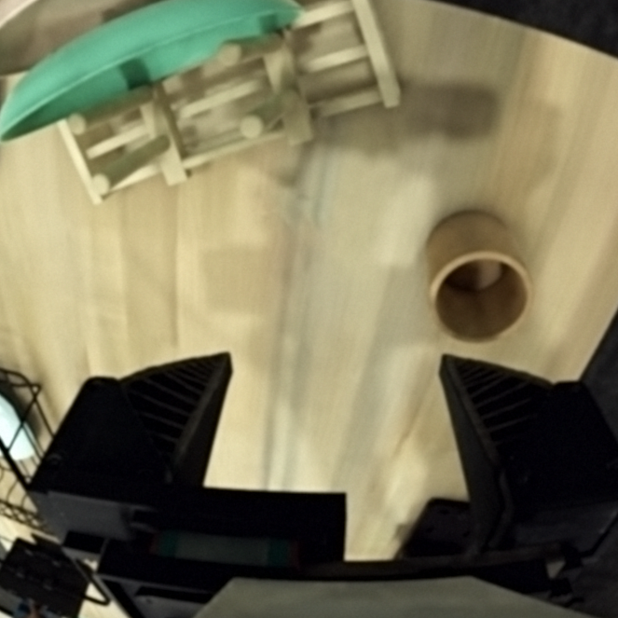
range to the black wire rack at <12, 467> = 38 cm.
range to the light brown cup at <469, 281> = 30 cm.
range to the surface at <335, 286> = 32 cm.
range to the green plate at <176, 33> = 11 cm.
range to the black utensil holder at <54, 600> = 57 cm.
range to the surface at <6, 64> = 15 cm.
